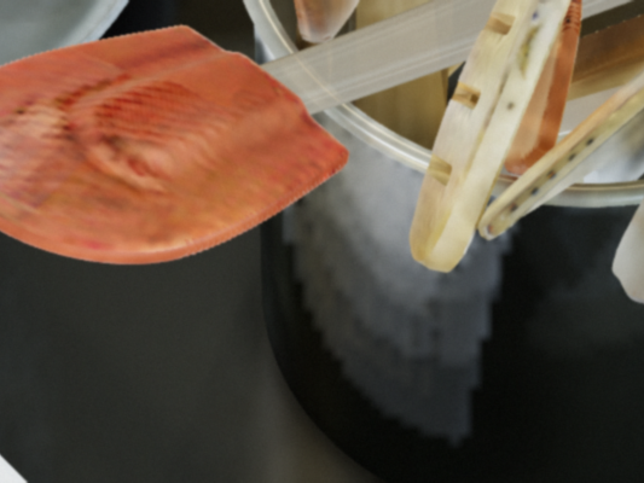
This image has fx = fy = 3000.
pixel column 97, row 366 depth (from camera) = 75.4 cm
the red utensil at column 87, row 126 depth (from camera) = 54.6 cm
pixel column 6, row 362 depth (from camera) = 75.4 cm
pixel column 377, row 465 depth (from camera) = 73.1 cm
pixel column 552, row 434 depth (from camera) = 69.2 cm
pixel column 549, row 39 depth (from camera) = 49.0 cm
